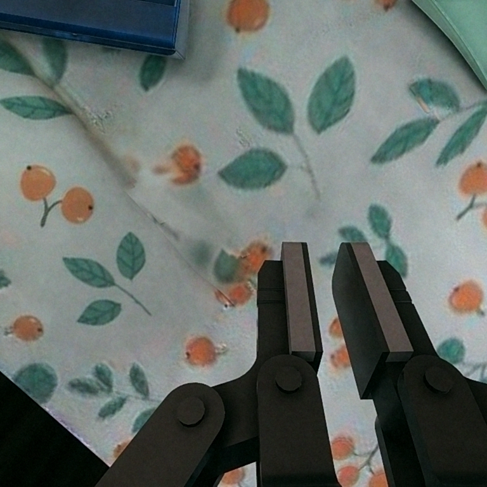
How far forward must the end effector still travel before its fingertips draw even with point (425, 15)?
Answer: 185 mm
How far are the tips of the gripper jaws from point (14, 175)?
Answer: 225 mm
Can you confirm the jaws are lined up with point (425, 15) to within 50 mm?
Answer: no
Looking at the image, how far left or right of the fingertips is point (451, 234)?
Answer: right by 119 mm
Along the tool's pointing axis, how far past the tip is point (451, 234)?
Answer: 119 mm
